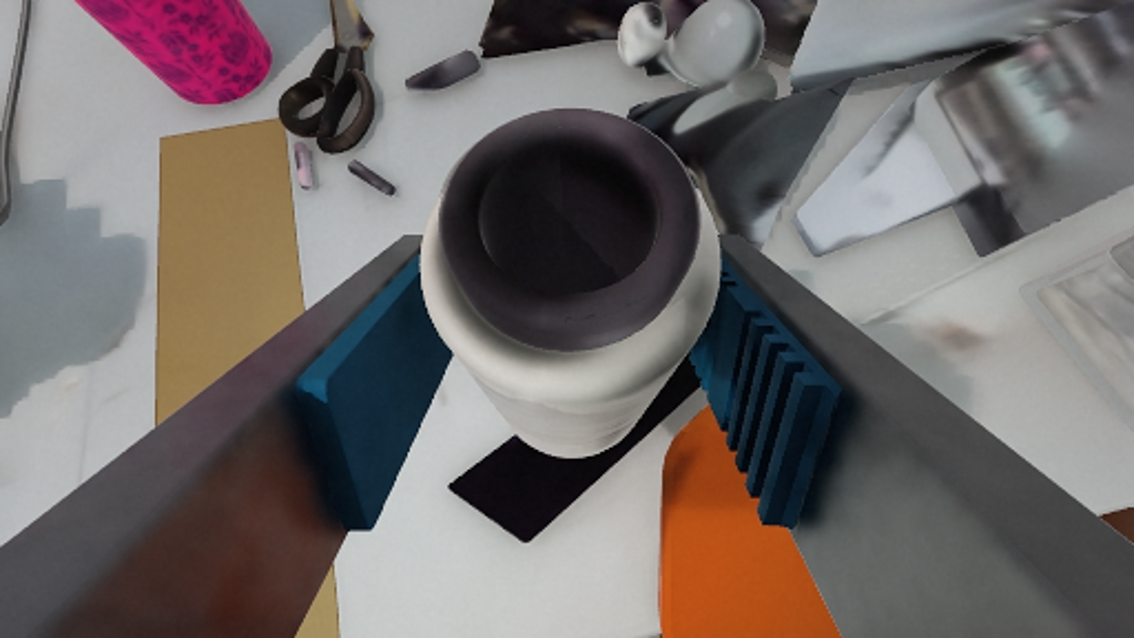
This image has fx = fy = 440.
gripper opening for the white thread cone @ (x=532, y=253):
38mm
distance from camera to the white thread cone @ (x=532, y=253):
85mm
